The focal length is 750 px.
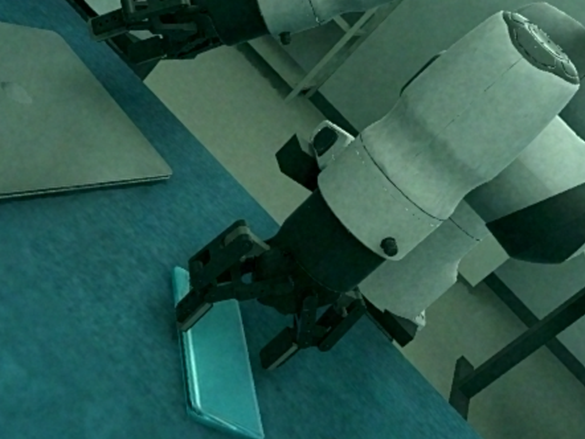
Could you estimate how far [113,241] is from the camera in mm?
635

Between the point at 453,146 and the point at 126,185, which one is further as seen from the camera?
the point at 126,185

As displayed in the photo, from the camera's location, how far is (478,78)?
484mm

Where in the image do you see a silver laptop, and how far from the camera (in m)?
[4,78], 0.662 m

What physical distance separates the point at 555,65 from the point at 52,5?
633mm

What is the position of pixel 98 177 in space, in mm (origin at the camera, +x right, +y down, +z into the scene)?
(-173, -37, 663)

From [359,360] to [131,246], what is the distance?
0.991 feet

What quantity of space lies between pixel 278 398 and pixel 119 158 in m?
0.27

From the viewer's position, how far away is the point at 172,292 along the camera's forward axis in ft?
2.12

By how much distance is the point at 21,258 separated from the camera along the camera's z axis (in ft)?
1.75

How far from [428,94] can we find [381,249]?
0.365 feet

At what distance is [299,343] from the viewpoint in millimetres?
625

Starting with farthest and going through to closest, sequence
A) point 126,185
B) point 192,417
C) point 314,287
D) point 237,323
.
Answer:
point 126,185, point 237,323, point 314,287, point 192,417

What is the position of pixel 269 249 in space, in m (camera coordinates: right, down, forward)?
(-0.018, 0.023, 0.570)

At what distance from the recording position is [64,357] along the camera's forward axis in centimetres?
49.6

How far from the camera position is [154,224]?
0.71m

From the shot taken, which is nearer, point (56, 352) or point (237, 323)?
point (56, 352)

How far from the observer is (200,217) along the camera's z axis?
0.79 meters

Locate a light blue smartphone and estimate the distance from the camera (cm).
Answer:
(219,388), 58.4 cm
